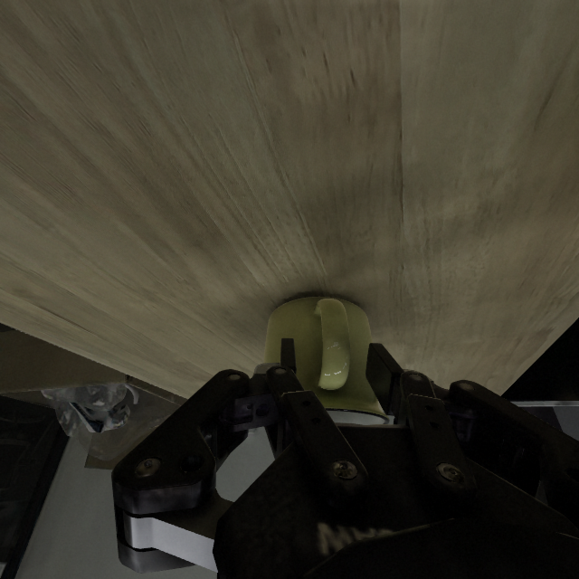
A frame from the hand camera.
Q: Need the closer of the point at (232, 534) and the point at (276, 250) to the camera.
A: point at (232, 534)
Q: Need the closer of the point at (429, 454) and the point at (479, 337) to the camera.
A: point at (429, 454)
Q: Need the closer of the point at (465, 261) and the point at (497, 396) to the camera.
A: point at (497, 396)
